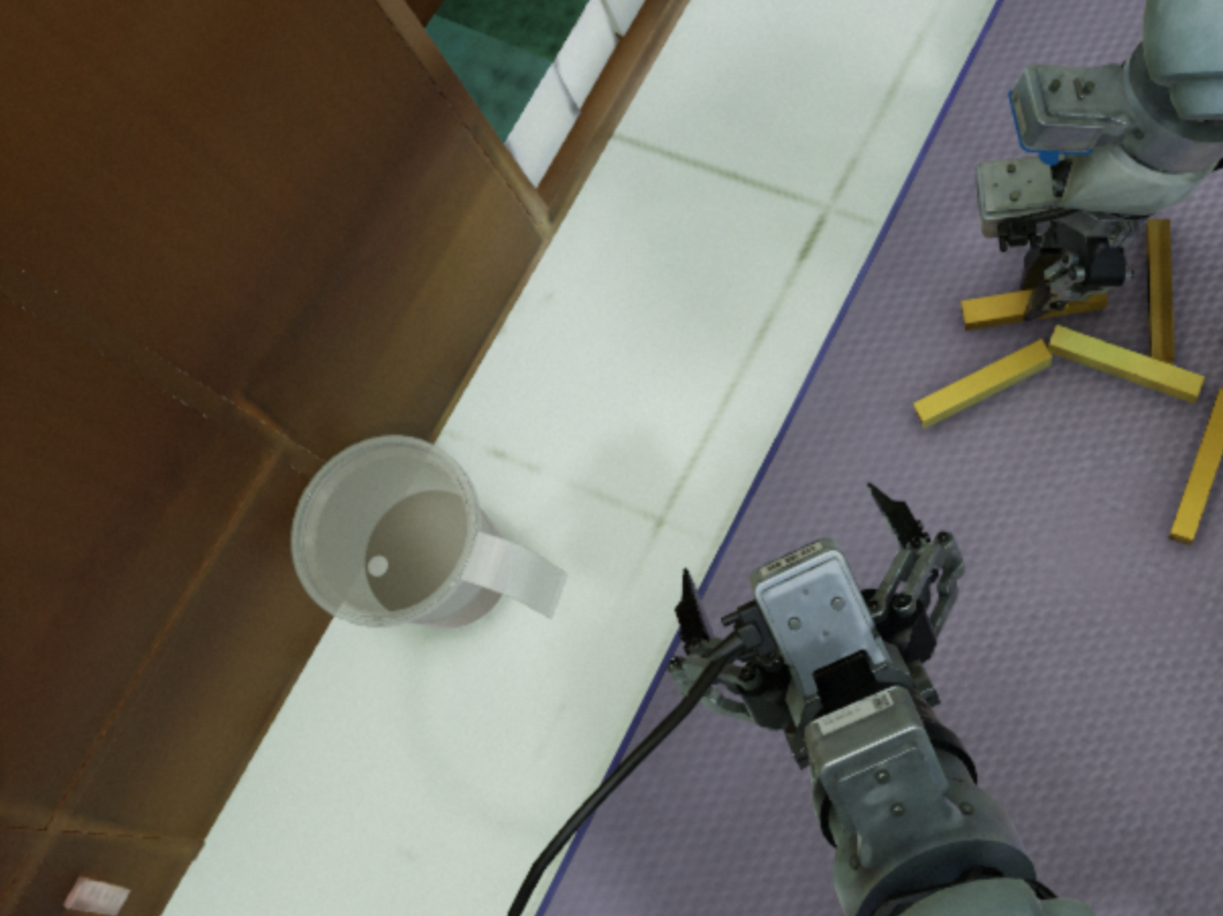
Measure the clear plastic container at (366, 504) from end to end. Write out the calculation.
Actual size ≈ 12.1 cm
Opposite edges: (313, 600), (452, 461)
Apparent size = √((452 − 313)² + (600 − 461)²) = 197 px
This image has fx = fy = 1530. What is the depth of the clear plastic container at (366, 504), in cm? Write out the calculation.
Depth = focal length × actual size ÷ apparent size = 1530 × 12.1 ÷ 197 = 94.0 cm
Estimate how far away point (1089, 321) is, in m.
1.05
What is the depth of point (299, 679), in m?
1.07
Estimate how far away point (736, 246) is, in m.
1.12
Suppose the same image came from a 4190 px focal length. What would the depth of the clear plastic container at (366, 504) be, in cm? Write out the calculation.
Depth = focal length × actual size ÷ apparent size = 4190 × 12.1 ÷ 197 = 257.4 cm
